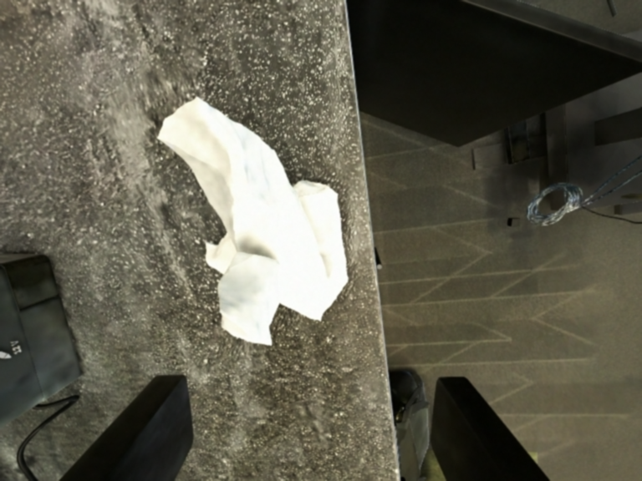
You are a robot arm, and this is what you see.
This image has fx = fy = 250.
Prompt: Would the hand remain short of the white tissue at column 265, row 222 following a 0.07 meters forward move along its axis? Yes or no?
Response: yes

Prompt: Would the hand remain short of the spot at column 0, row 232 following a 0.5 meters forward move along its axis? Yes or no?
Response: no

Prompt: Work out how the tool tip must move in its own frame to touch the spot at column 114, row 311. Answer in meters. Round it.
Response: left by 0.23 meters, down by 0.08 meters, forward by 0.21 meters

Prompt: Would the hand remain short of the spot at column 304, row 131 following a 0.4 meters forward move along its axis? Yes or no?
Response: no

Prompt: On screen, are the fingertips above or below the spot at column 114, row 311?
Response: below

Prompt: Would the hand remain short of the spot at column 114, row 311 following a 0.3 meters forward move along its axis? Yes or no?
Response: no

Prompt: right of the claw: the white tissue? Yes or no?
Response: no

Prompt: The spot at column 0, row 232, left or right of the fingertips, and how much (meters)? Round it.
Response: left by 0.36 meters

